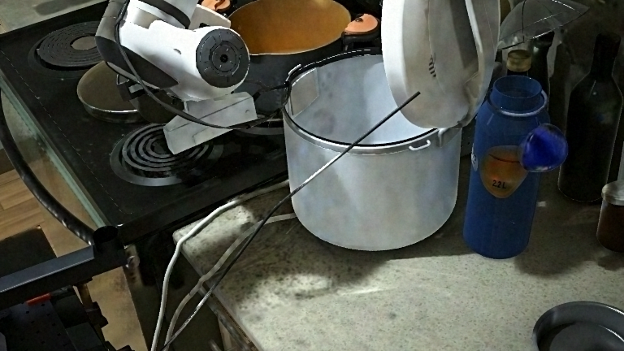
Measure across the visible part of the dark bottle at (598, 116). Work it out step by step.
Physical size ≈ 7.2 cm
Edges: (568, 111), (619, 121)
Apparent size = √((619 - 568)² + (121 - 111)²) = 52 px
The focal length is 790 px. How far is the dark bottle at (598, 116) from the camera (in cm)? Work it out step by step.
Distance = focal length × physical size / apparent size = 790 × 7.2 / 52 = 109.4 cm
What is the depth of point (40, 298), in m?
1.27
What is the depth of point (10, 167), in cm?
296.1
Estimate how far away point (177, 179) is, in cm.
127.9
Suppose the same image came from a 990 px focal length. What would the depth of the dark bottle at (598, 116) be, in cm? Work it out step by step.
Distance = focal length × physical size / apparent size = 990 × 7.2 / 52 = 137.1 cm
